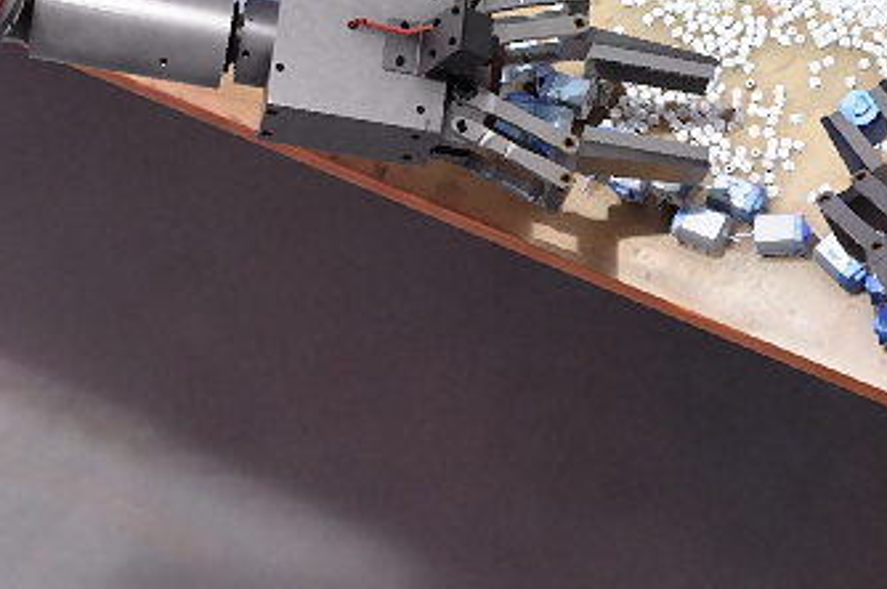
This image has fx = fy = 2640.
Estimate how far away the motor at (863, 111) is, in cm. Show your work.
Real span ≈ 2.7 cm
Endpoints: (847, 95), (886, 134)
Span in the image = √((886 − 847)² + (134 − 95)²) = 55 px
Distance = focal length × real span ÷ span in the image = 2640 × 2.7 ÷ 55 = 129.6 cm
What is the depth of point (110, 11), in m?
1.190
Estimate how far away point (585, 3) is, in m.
1.268
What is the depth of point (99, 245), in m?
2.211
